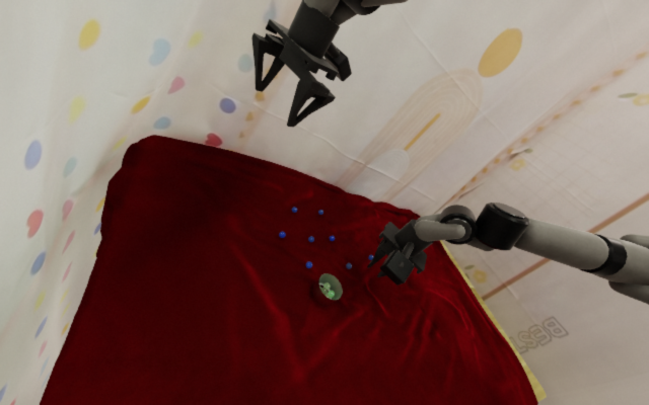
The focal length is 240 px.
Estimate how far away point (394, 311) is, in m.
0.553
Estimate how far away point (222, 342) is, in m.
0.327
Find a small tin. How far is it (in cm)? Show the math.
Pixel: (333, 280)
Opposite edges: (316, 300), (337, 280)
Size in pixels = sqrt((337 - 316)^2 + (300 - 280)^2) = 29 px
Actual size ≈ 5.7 cm
Depth = focal length * actual size / size in pixels = 240 * 5.7 / 29 = 47.2 cm
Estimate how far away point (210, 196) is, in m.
0.484
